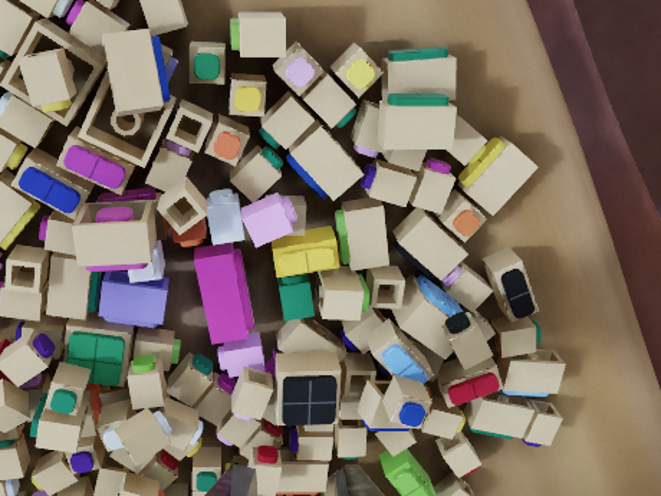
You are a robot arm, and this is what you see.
range to the beige brick at (395, 124) - 169 mm
viewer distance to pixel (43, 351) - 180 mm
closer one (pixel (436, 473), the magenta brick at (222, 258)) - the magenta brick at (222, 258)
Distance (the beige brick at (395, 124), pixel (345, 151)) - 20 mm
pixel (306, 19) depth - 175 mm
depth of pixel (345, 151) - 185 mm
camera depth of pixel (474, 210) - 186 mm
